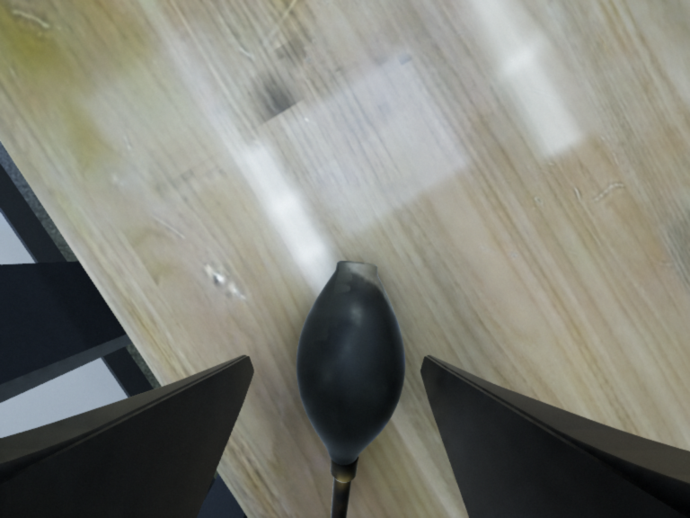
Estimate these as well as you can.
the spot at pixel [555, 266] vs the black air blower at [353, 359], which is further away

the spot at pixel [555, 266]

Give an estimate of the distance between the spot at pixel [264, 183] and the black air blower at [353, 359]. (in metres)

around 0.108 metres

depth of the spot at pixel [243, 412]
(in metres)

around 0.143 metres

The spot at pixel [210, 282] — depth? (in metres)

around 0.140 metres

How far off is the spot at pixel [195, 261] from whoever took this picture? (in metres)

around 0.139 metres

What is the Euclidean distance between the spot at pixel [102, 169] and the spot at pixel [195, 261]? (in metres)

around 0.073 metres

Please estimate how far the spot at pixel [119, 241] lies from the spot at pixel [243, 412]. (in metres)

around 0.125 metres

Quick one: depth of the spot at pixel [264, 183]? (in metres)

around 0.138 metres

